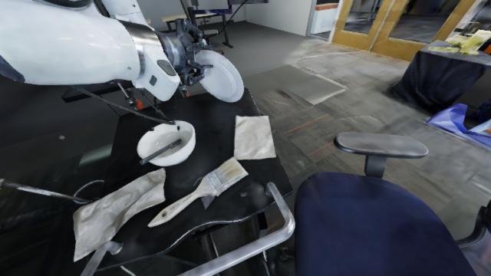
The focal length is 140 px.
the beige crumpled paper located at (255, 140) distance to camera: 39.8 cm
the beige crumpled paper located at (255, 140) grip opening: 10.5 cm
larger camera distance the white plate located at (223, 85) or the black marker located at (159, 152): The white plate
